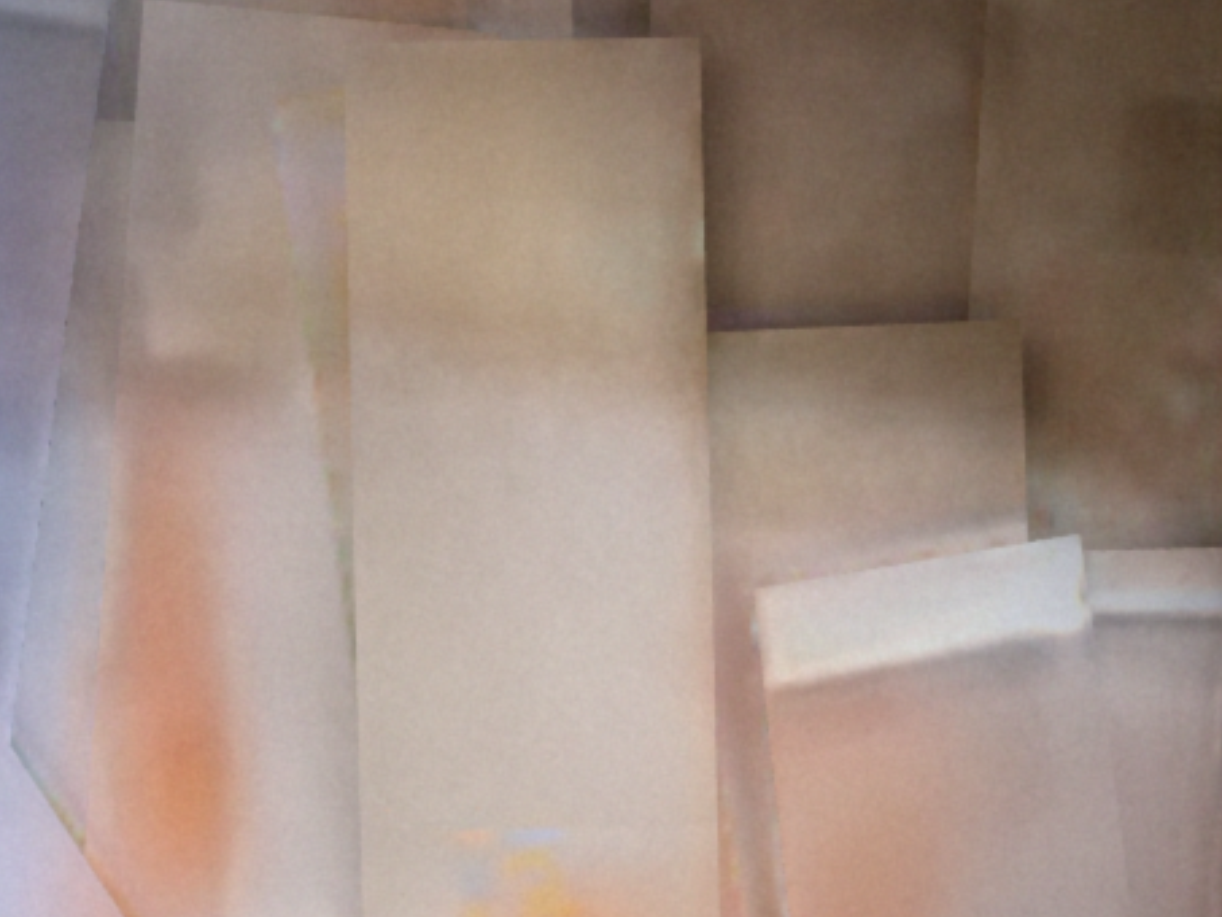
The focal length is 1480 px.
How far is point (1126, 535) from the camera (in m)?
0.203
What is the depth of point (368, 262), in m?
0.188
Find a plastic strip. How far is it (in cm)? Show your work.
Pixel: (600, 910)
Opposite edges: (356, 621), (711, 613)
Apparent span = √((711 - 356)² + (621 - 613)²) = 355 px
True span ≈ 4.5 cm
Distance = focal length · true span / apparent span = 1480 · 4.5 / 355 = 18.8 cm
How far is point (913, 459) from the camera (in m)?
0.194
